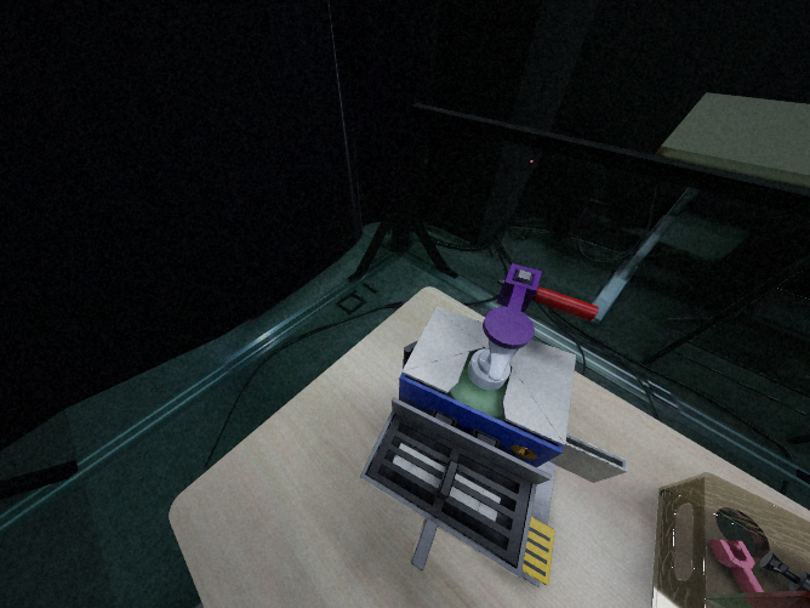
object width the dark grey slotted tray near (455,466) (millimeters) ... 63
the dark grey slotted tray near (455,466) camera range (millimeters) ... 240
